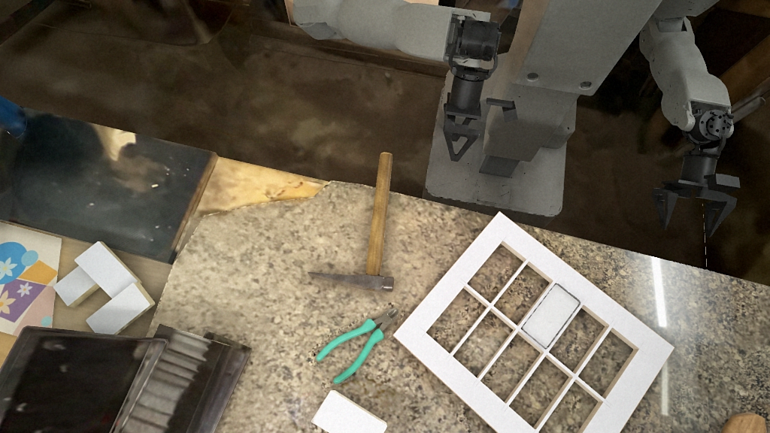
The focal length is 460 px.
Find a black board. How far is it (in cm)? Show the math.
Pixel: (86, 177)
Edges: (20, 167), (196, 209)
Span in the image = √((196 - 20)² + (209 - 167)²) = 181 px
Physical span ≈ 36.0 cm
Distance from the camera = focal length × physical span / span in the image = 460 × 36.0 / 181 = 91.5 cm
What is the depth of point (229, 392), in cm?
74.0
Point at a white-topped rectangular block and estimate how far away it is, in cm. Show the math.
Pixel: (119, 313)
Edges: (111, 300), (130, 323)
Span in the image = √((130 - 111)² + (323 - 300)²) = 30 px
Physical span ≈ 5.2 cm
Distance from the camera = focal length × physical span / span in the image = 460 × 5.2 / 30 = 79.7 cm
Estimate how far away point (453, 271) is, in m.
0.81
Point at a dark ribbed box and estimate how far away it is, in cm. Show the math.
Pixel: (169, 398)
Edges: (149, 380), (211, 400)
Span in the image = √((211 - 149)² + (400 - 380)²) = 65 px
Physical span ≈ 9.8 cm
Distance from the camera = focal length × physical span / span in the image = 460 × 9.8 / 65 = 69.4 cm
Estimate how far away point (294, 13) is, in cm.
104.4
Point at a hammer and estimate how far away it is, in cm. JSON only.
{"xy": [375, 259], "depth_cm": 80.8}
